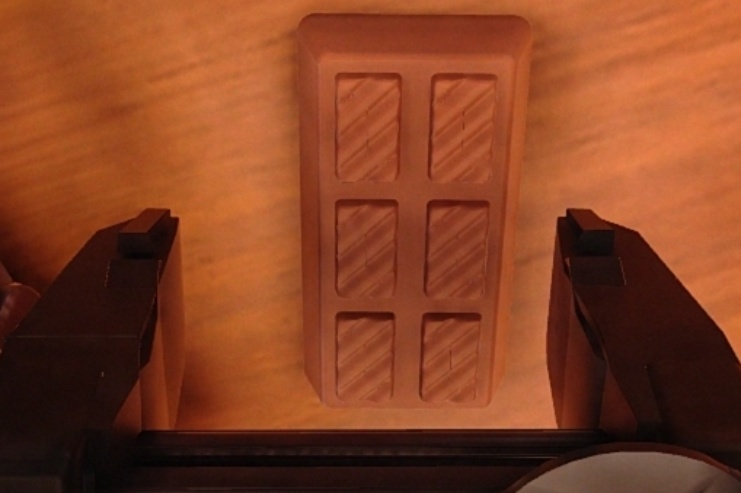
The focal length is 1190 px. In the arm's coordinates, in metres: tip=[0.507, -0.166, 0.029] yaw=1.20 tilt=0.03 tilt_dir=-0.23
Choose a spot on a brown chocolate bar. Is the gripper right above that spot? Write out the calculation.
Brown chocolate bar: pixel (382, 307)
Going straight down, the gripper lands at: (365, 250)
Error right in the image ≈ 0.003 m
Error up in the image ≈ -0.012 m
Image right, in the arm's axes = (cos(yaw), sin(yaw)) = (cos(1.20), sin(1.20)) = (0.362, 0.932)
Image up, in the arm's axes = (-sin(yaw), cos(yaw)) = (-0.932, 0.362)
Move = error right · image right + error up · image up = 0.003 · (0.362, 0.932) + (-0.012) · (-0.932, 0.362) = (0.012, -0.002) m
Goal = tip + move = (0.507, -0.166) + (0.012, -0.002) = (0.519, -0.168) m
Length of the move = √(0.012² + (-0.002)²) = 0.012 m
Lined up (within 0.02 m)? 0.012 < 0.02, so yes
